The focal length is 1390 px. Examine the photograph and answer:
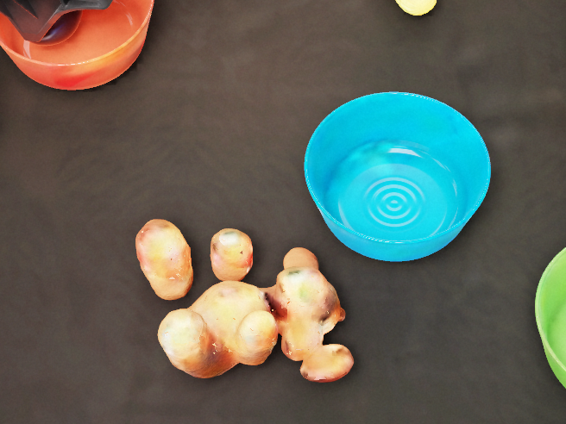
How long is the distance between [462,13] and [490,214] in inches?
6.88

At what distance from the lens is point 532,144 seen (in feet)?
3.08

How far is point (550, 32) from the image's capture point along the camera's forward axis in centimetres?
99.3

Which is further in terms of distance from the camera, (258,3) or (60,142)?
(258,3)

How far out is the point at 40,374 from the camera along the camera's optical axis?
853 millimetres

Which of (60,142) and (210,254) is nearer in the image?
(210,254)

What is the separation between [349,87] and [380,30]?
57 millimetres

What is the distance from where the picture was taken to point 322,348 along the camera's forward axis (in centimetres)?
82.8

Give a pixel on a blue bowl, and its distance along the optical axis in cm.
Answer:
[377, 174], 92.5 cm

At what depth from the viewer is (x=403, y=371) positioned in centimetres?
84.8

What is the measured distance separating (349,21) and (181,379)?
30.7cm

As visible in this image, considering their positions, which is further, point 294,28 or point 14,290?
point 294,28

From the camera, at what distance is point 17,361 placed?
85.9 centimetres

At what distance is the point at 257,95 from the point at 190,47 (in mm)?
66

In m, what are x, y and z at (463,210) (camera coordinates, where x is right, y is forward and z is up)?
(0.117, 0.900, 0.001)

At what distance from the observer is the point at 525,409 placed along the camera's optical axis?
832 millimetres

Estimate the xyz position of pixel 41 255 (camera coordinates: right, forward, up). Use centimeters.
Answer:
(-15.7, 90.1, -2.8)

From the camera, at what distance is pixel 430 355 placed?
85.3 cm
